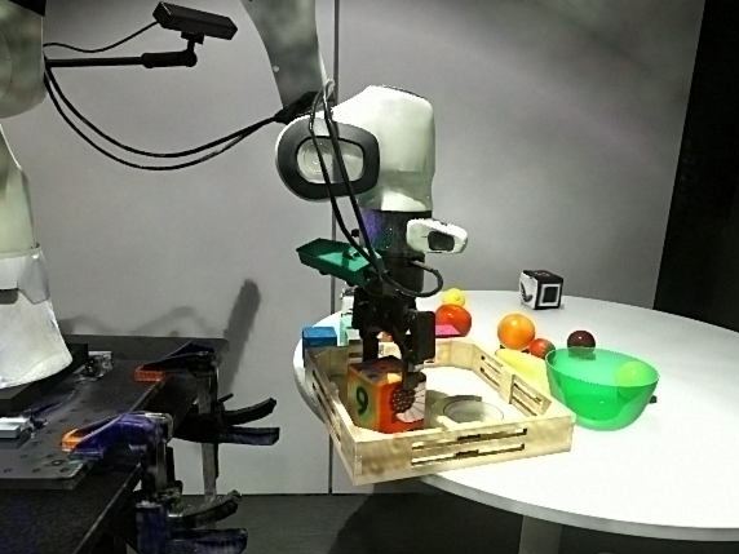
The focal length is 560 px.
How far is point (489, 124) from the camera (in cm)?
152.8
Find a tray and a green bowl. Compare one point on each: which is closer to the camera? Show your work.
Tray: pixel (470, 364), depth ~ 93.2 cm
Green bowl: pixel (601, 388), depth ~ 70.2 cm
Depths: 70.2 < 93.2
Closer: green bowl
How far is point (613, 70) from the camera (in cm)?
151.6
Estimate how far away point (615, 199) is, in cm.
161.5
